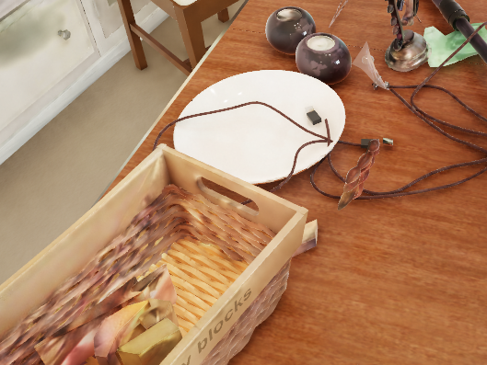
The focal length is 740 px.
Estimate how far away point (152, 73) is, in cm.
238.6
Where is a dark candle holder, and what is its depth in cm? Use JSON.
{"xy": [297, 26], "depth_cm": 106.3}
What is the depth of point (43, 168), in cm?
209.8
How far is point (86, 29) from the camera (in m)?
2.29
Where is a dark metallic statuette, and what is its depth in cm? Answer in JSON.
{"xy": [406, 40], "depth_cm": 105.2}
